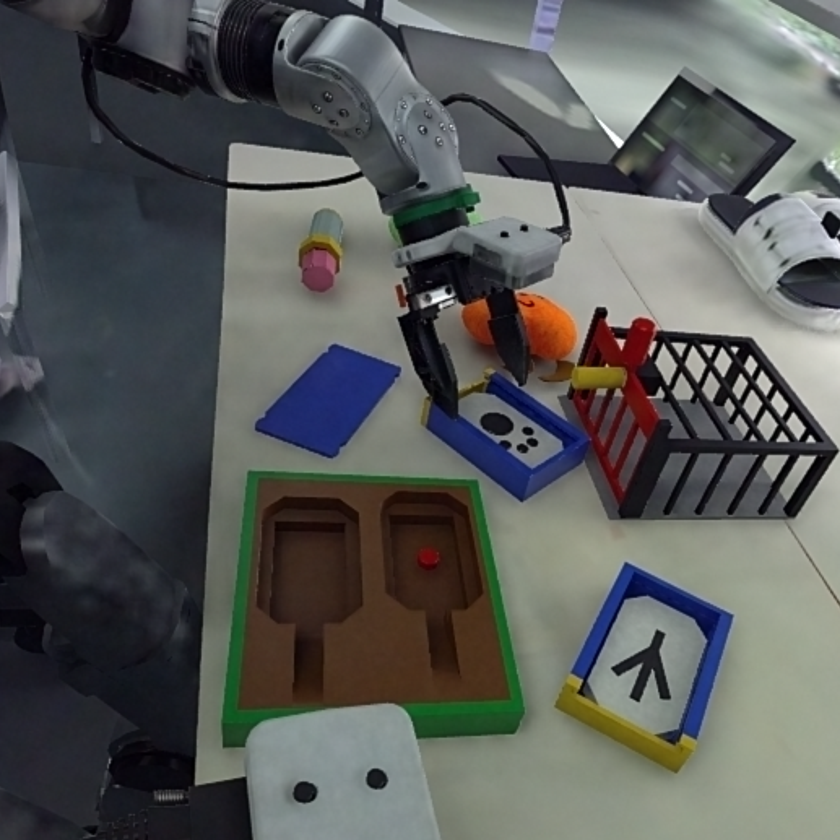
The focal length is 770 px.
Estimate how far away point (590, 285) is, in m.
0.783
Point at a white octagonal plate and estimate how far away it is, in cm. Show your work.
Pixel: (662, 647)
Opposite edges: (604, 644), (691, 685)
Span in pixels = sqrt((691 - 604)^2 + (685 - 644)^2) = 96 px
Physical span: about 5.2 cm
Distance = focal length * physical span / span in pixels = 770 * 5.2 / 96 = 41.7 cm
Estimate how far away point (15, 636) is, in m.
1.180
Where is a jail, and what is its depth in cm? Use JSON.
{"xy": [637, 471], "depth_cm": 50.2}
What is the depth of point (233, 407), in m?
0.529
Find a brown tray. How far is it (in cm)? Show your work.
Pixel: (356, 574)
Opposite edges: (234, 609), (501, 596)
Span in pixels = sqrt((501 - 234)^2 + (609 - 596)^2) = 267 px
Physical span: about 13.9 cm
Distance = focal length * physical span / span in pixels = 770 * 13.9 / 267 = 40.1 cm
